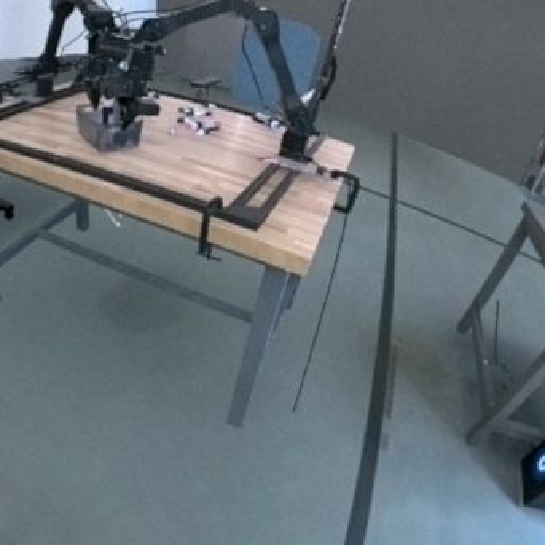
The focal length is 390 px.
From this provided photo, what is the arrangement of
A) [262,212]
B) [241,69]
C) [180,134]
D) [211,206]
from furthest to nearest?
1. [241,69]
2. [180,134]
3. [262,212]
4. [211,206]

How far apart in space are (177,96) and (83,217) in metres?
0.801

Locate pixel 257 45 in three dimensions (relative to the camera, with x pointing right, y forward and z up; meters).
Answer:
(-0.094, 2.049, 1.331)

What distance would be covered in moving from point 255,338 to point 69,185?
571 mm

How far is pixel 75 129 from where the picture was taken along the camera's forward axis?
3.234ft

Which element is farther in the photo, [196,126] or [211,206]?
[196,126]

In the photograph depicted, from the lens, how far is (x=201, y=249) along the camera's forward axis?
736 mm

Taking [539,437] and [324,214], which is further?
[539,437]

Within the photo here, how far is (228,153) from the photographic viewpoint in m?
1.027

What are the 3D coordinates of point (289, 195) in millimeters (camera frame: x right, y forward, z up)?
(38, 898, 179)

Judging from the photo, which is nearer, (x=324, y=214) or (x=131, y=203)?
(x=131, y=203)

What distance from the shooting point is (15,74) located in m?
1.357

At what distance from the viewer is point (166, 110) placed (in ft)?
4.098

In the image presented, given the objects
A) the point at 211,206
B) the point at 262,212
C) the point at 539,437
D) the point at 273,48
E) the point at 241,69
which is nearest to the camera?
the point at 211,206

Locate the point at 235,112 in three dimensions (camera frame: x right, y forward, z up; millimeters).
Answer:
(-139, 1366, 589)

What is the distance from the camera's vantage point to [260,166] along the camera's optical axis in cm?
100.0

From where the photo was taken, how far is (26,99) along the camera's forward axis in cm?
108.8

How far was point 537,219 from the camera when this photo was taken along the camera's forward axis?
130.2 centimetres

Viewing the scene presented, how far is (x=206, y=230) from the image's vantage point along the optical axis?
0.710 m

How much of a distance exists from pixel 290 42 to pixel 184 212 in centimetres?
176.4

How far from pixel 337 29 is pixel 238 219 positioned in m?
0.817

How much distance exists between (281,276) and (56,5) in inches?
40.91

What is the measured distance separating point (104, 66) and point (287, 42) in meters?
1.462
